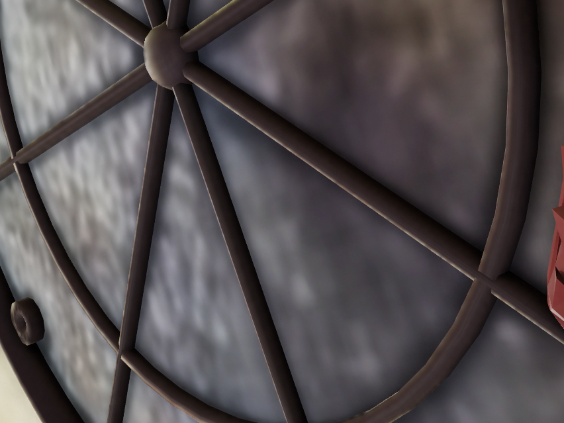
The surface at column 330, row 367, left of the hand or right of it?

right

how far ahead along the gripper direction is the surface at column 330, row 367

That'd be 0.031 m.

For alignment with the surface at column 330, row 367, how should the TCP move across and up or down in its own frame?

Move 0.011 m to the right and 0.035 m down.

